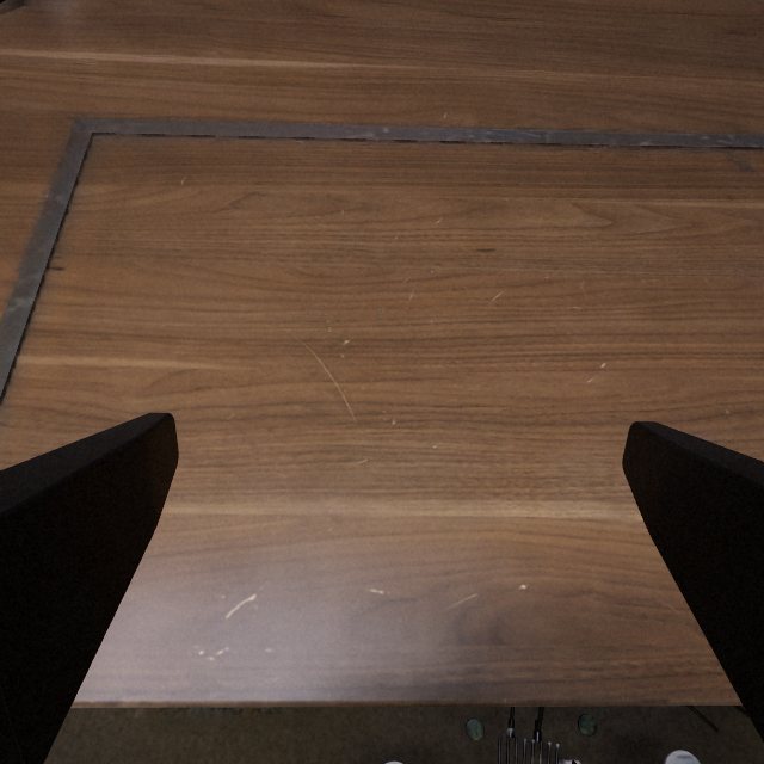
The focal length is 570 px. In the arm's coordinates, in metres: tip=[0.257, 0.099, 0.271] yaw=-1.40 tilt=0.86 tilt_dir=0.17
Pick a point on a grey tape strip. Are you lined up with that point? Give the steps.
Grey tape strip: pixel (32, 278)
Spot straight below the gripper: (368, 594)
Error right in the picture ≈ -0.264 m
Error up in the picture ≈ 0.226 m
Picture right, in the arm's axes = (cos(yaw), sin(yaw)) = (cos(-1.40), sin(-1.40)) = (0.170, -0.985)
Picture up, in the arm's axes = (-sin(yaw), cos(yaw)) = (0.985, 0.170)
Move = error right × picture right + error up × picture up = -0.264 × (0.170, -0.985) + 0.226 × (0.985, 0.170) = (0.178, 0.298) m
Target = tip + move = (0.257, 0.099) + (0.178, 0.298) = (0.435, 0.397) m
Distance to move = √(0.178² + 0.298²) = 0.347 m
Lined up (within 0.02 m)? 0.347 ≥ 0.02, so no
